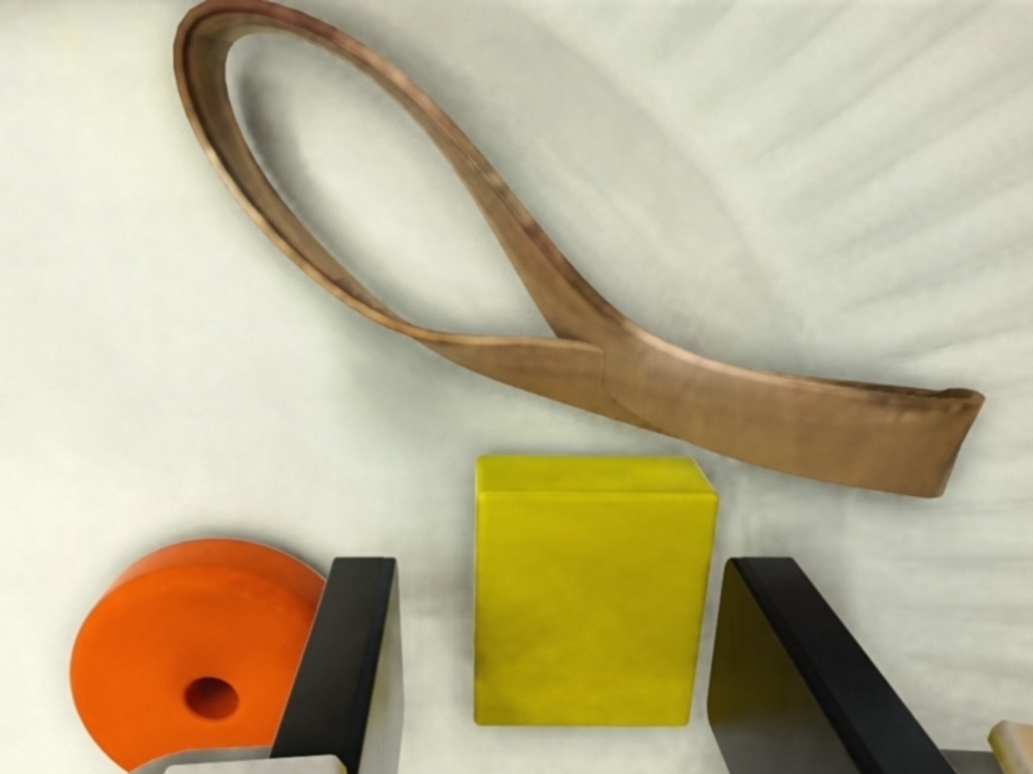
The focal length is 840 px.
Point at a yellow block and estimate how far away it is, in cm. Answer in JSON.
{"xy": [624, 576], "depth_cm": 9.6}
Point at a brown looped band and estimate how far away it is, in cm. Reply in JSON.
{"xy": [596, 338], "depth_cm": 8.3}
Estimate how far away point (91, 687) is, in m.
0.10
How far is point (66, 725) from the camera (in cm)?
12.1
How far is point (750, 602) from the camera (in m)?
0.08
